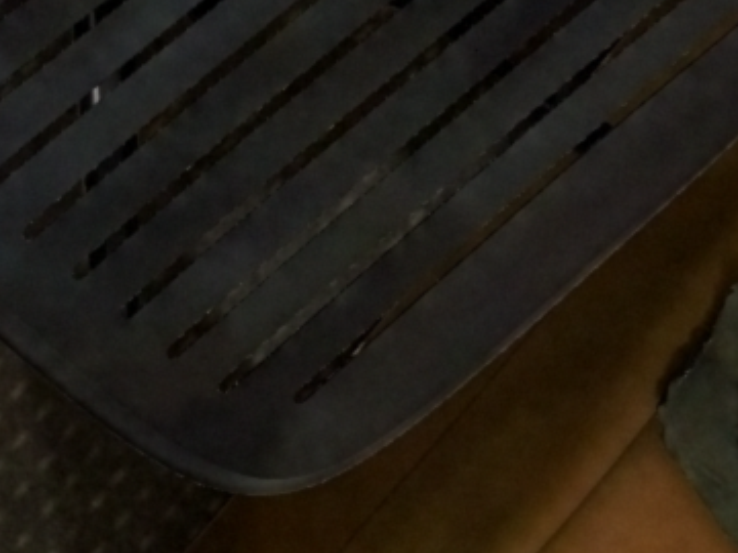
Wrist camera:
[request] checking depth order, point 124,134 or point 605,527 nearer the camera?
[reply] Point 124,134
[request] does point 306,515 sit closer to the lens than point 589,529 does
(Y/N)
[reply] N
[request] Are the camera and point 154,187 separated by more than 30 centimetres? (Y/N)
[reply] Y
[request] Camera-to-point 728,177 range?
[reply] ~76.6 centimetres
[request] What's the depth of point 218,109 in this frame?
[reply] ~59.0 centimetres
